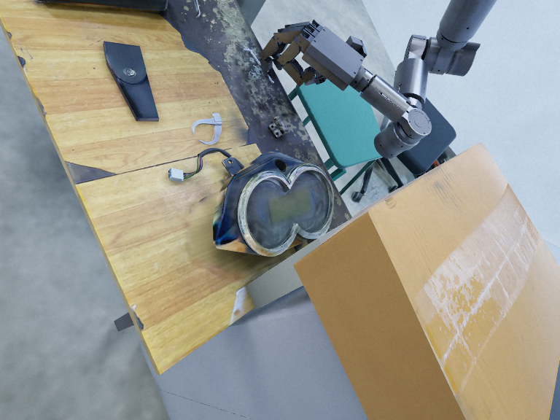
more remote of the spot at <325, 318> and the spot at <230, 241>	The spot at <230, 241>
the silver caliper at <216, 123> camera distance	23 in
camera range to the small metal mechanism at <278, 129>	26 in
